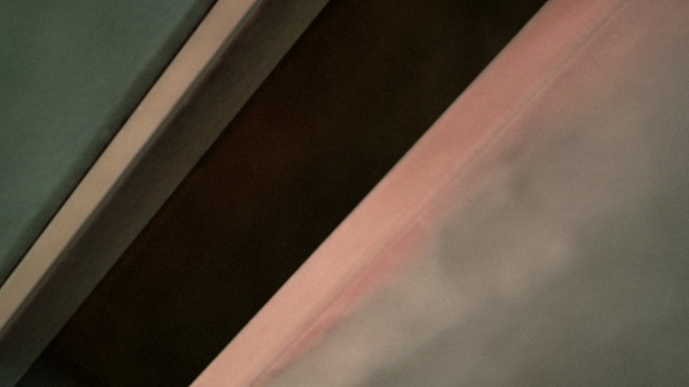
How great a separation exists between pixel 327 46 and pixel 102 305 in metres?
0.430

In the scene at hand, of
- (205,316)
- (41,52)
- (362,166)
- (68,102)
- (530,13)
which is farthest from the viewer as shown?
(205,316)

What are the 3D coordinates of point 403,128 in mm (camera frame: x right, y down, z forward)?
(66, -73, 747)

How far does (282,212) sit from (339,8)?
241 mm

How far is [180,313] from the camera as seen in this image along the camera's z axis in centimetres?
83.3

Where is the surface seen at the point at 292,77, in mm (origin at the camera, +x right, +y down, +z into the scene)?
(-58, -127, 732)

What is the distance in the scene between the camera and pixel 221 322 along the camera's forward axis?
83.6 centimetres

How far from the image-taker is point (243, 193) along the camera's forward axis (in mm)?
778

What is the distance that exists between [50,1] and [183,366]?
1.971 feet

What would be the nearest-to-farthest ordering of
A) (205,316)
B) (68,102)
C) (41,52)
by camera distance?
(41,52) < (68,102) < (205,316)

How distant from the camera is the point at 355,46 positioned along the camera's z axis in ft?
2.358

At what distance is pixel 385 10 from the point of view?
0.706 meters

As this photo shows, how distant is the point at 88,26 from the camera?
39.2 cm

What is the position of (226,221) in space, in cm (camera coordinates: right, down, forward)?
(-14.1, 3.4, 79.0)

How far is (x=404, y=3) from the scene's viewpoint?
27.66 inches

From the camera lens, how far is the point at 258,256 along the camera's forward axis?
0.804 metres

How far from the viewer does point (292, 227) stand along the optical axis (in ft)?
2.593

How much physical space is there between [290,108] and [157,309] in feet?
1.021

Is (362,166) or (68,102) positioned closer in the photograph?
(68,102)

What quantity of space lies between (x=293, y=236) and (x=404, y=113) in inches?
7.75

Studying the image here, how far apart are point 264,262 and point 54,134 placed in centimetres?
39.7

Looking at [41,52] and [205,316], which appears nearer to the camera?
[41,52]

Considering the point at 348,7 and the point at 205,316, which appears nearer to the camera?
the point at 348,7
